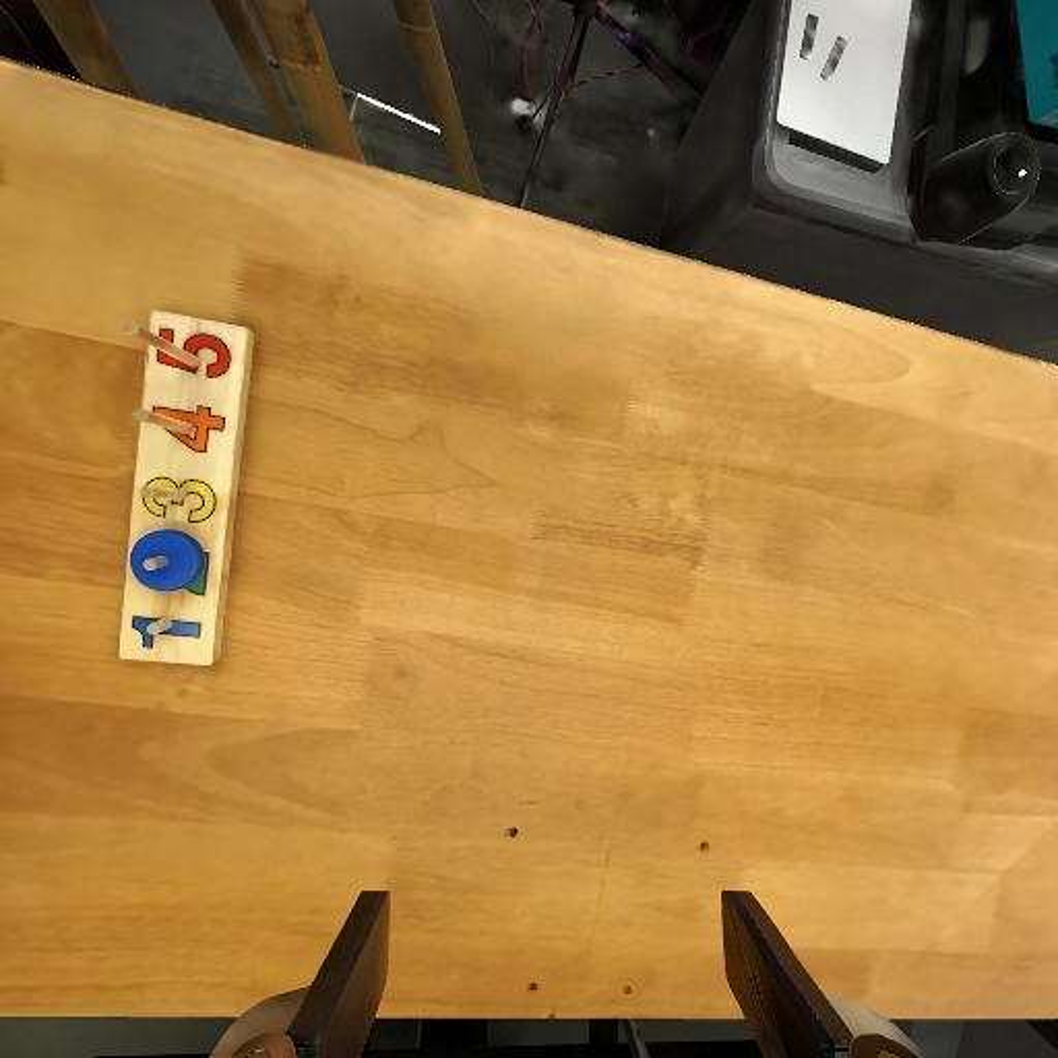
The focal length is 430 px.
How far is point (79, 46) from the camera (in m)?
0.384
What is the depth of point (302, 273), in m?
0.280
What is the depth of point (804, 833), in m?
0.365
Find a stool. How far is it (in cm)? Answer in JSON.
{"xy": [292, 27], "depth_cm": 32.7}
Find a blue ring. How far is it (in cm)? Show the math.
Position in the image: (178, 569)
Endpoints: (168, 529), (168, 590)
Size in pixels = 590 − 529 = 61 px
Physical size ≈ 3.7 cm
Depth = focal length × physical size / size in pixels = 430 × 3.7 / 61 = 26.1 cm
